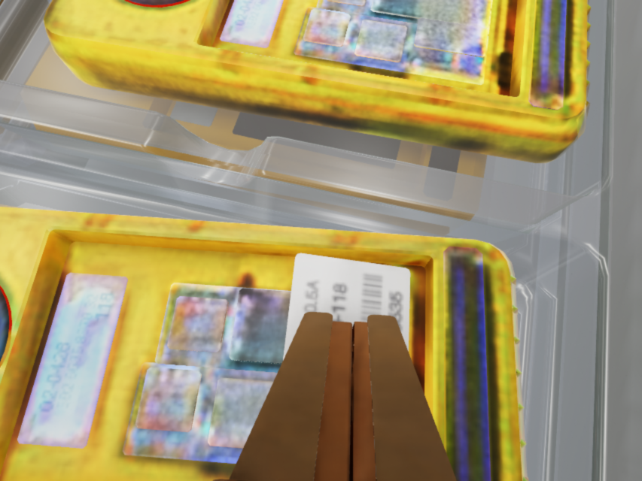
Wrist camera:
Operator: How far off is the spot at pixel [84, 18] from whoever took this picture?
Robot: 4.4 inches.
Operator: Tell me which of the spot at pixel [20, 288] and the spot at pixel [205, 35] sits nearer to the lens.
Robot: The spot at pixel [20, 288].
Operator: Compute the depth of the spot at pixel [185, 49] in camera coordinates.
Robot: 4.2 inches.
Operator: Is the gap between the camera and the spot at pixel [184, 287] smaller than 9 inches? Reply YES or NO.
Robot: YES.
Operator: Tell me how far into the scene the spot at pixel [223, 89] sits, measured from the camera.
Robot: 4.4 inches.
Operator: Looking at this photo, what's the depth of the spot at pixel [68, 278]?
Robot: 3.8 inches.
